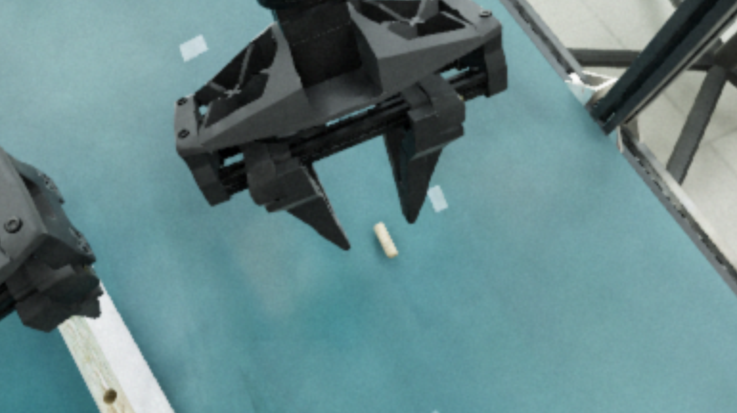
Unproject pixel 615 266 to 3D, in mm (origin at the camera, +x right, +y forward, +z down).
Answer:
(159, 347, 39)

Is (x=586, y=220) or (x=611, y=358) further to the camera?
(x=586, y=220)

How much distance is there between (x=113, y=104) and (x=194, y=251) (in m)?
0.15

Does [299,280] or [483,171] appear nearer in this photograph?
[299,280]

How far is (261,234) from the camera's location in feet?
1.15

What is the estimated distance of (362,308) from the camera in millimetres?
335

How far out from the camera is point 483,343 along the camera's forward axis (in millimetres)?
330

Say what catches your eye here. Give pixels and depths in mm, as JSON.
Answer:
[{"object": "board", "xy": [110, 373], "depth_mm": 268}]

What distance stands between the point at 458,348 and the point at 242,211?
0.574 ft

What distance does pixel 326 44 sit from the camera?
0.21 m

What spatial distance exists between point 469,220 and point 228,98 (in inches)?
7.94

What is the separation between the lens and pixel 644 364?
1.074ft

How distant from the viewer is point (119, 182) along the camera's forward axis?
0.36 m

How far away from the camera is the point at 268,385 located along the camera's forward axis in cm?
31.9

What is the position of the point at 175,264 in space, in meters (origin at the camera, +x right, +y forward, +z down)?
(-0.139, 0.344, 0.042)

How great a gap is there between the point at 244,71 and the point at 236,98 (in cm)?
1.3

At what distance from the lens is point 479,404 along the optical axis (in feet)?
1.04
